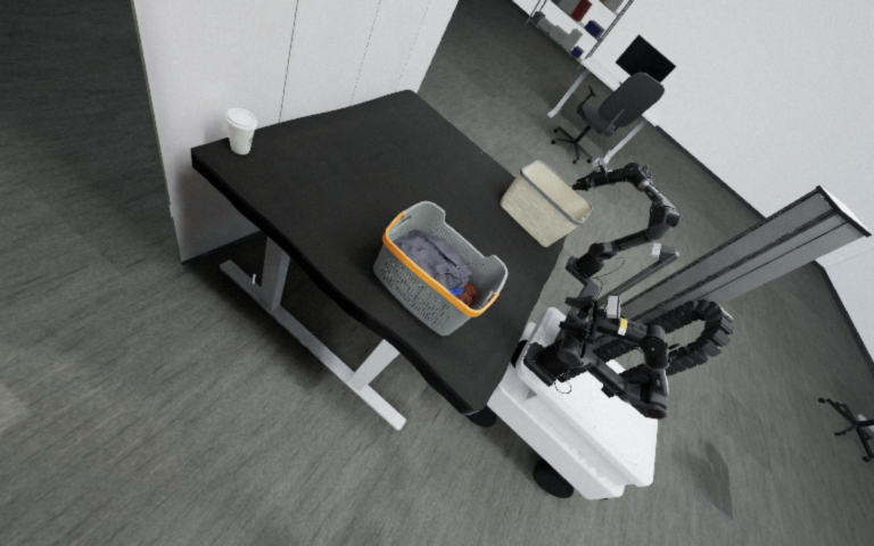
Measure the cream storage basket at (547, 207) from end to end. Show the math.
Actual size ~ 33.8 cm
Endpoints: (516, 176), (572, 230)
Size in the image = sqrt((572 - 516)**2 + (230 - 176)**2) = 78 px
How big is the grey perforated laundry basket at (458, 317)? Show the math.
Actual size ~ 36.8 cm
Endpoints: (388, 227), (484, 311)
Size in the image = sqrt((484 - 388)**2 + (311 - 227)**2) = 128 px
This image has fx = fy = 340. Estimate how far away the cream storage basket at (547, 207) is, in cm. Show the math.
Distance from the camera = focal length * actual size / size in the image = 340 * 33.8 / 78 = 147.3 cm
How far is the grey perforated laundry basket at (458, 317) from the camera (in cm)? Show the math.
Distance from the camera = focal length * actual size / size in the image = 340 * 36.8 / 128 = 97.7 cm
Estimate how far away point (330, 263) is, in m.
1.043
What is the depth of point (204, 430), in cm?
128.4
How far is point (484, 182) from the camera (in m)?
1.675
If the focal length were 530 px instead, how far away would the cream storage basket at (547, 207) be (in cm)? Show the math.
Distance from the camera = focal length * actual size / size in the image = 530 * 33.8 / 78 = 229.7 cm
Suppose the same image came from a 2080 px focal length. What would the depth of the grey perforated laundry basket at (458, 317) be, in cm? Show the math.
Distance from the camera = focal length * actual size / size in the image = 2080 * 36.8 / 128 = 598.0 cm
